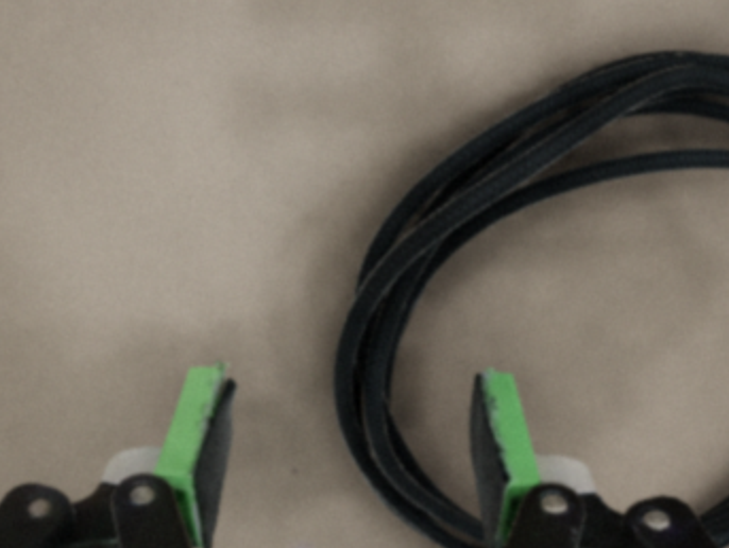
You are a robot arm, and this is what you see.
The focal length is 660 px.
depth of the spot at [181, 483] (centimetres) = 11.9
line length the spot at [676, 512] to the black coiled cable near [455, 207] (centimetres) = 7.1
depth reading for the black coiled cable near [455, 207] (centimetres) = 12.4
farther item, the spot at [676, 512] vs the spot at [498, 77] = spot at [498, 77]
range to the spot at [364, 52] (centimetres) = 14.6
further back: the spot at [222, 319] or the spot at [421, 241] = spot at [222, 319]
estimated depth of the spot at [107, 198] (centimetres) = 15.9
